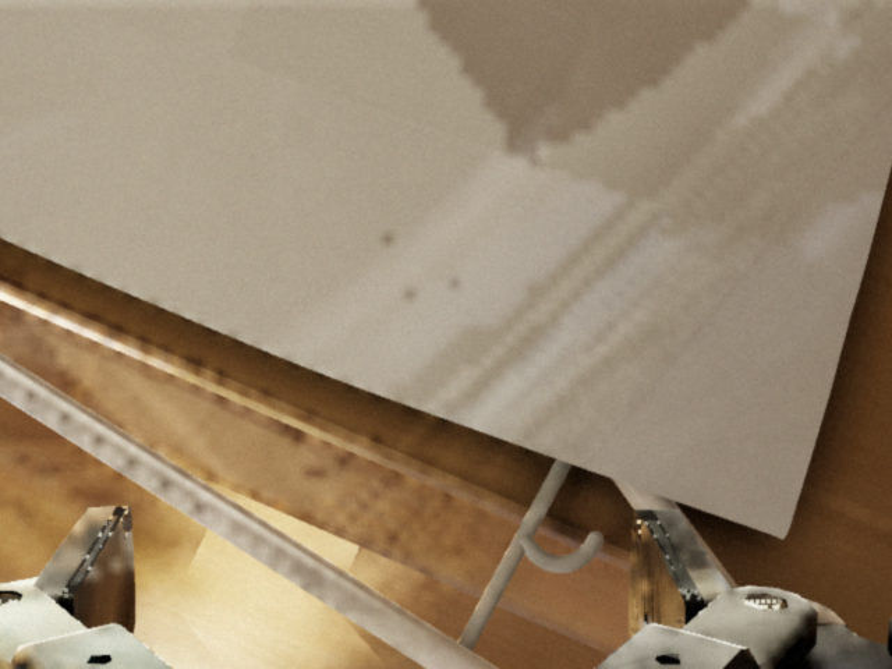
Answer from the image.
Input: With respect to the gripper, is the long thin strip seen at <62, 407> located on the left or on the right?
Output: left
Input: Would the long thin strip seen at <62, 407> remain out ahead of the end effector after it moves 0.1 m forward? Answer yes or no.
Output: no
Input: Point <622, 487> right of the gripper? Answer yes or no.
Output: yes
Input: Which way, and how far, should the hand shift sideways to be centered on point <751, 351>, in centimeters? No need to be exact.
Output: right: 7 cm
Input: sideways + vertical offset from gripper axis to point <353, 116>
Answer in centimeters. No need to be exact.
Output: left: 1 cm / up: 7 cm
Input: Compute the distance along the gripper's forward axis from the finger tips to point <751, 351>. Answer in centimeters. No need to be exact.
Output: 5 cm
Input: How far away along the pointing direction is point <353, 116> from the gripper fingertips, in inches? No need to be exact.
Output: 3 in
